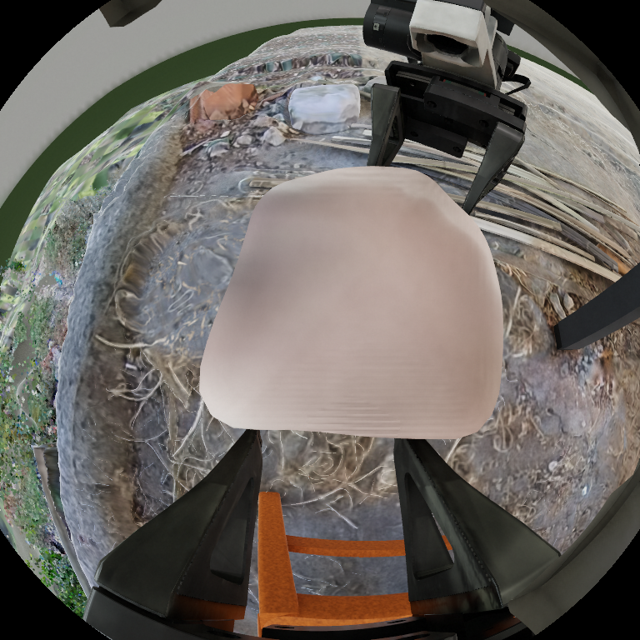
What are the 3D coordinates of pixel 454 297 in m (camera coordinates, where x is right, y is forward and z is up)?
(0.051, 0.091, 0.009)

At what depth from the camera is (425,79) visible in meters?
0.115

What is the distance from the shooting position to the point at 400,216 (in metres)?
0.113

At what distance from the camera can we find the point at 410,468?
0.074 m

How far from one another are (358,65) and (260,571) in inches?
67.99

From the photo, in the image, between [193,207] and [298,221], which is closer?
[298,221]

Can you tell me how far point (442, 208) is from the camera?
0.400ft

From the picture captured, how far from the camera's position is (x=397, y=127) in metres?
0.149

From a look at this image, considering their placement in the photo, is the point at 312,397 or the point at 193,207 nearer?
the point at 312,397

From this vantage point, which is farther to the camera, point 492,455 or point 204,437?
point 204,437

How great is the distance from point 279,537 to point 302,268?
28.6 cm

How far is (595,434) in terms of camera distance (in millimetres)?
263

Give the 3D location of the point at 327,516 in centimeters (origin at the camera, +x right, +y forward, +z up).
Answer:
(1.2, 32.2, -29.7)

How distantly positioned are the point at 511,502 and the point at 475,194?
0.451 m

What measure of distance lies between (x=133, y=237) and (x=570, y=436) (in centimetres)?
103.0

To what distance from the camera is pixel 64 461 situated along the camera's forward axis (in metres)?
0.305

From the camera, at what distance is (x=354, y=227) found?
10.6 cm
